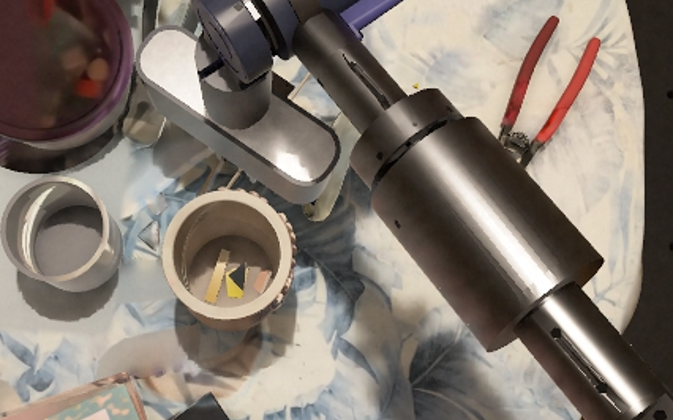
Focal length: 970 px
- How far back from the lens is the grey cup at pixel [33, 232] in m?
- 0.814 m
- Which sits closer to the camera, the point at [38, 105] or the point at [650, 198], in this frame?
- the point at [38, 105]
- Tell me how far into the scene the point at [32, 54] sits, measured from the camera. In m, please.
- 0.779 m
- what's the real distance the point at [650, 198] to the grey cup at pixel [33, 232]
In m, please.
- 0.761 m
